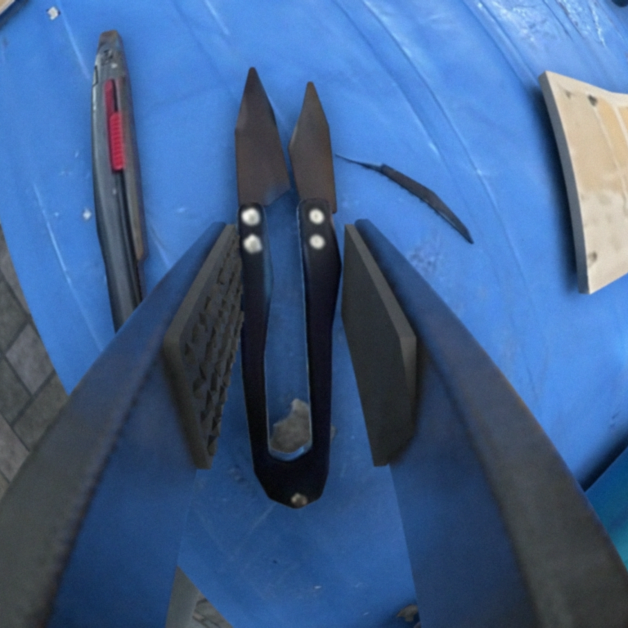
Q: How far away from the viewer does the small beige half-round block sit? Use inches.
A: About 3.8 inches.
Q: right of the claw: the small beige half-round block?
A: no
